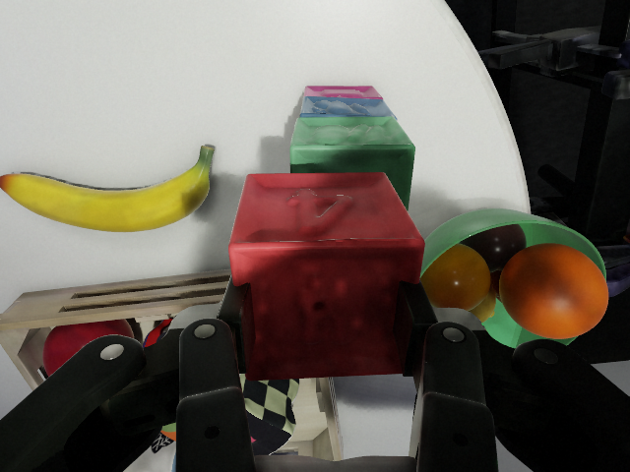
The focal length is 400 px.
Looking at this photo, what's the depth of the orange fruit? Use a full sentence.
Answer:
The distance from the camera to the orange fruit comes out to 28.0 cm.
Tell me whether the blue cube at (362,108) sits left of the fingers.
Answer:
Nope.
Per the end effector's camera, does it need to go up or down to point at the orange fruit? Use a full sentence.
Answer:
In the camera picture, the jaws need to travel toward the orange fruit by going down.
Tell me the gap between the fingertips and the banana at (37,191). Use a full sentence.
Answer:
Measured at the fingertips, my distance to the banana is 29.6 cm.
Would you say the orange fruit is left or right of the gripper? Use a full sentence.
Answer:
To bring the tool in line with the orange fruit, nudge it right.
How far should I advance the hand so its fingertips are level with the blue cube at (362,108)? Use a full sentence.
Answer:
In the pointing direction, the distance still to close between the jaws and the blue cube at (362,108) is 13.1 cm.
